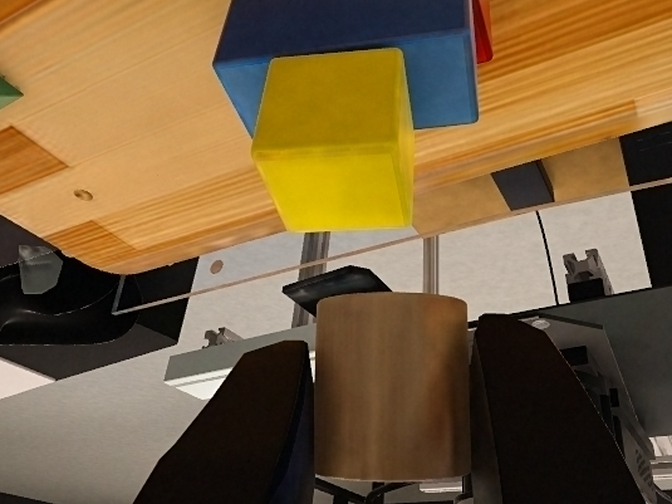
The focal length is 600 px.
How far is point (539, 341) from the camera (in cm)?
9.7
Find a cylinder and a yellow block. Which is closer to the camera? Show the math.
Cylinder: at (416, 417), depth: about 9.5 cm
Yellow block: at (362, 175), depth: about 12.3 cm
Depths: 9.5 < 12.3
Closer: cylinder
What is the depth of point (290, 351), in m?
0.10
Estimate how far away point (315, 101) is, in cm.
12.4
